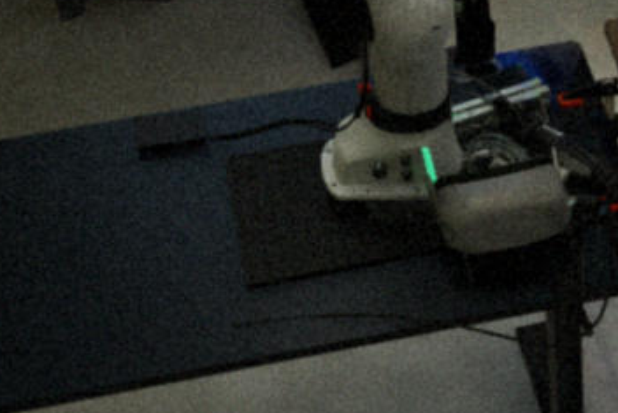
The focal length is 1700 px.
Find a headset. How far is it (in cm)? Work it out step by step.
Position in the image: (488, 222)
Edges: (437, 216), (565, 190)
Span in the image = sqrt((565 - 437)**2 + (216 - 190)**2) = 131 px
True span ~ 19.4 cm
Distance from the camera = focal length * true span / span in the image = 1700 * 19.4 / 131 = 251.8 cm
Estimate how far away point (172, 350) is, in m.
2.542
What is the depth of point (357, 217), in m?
2.697
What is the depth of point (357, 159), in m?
2.610
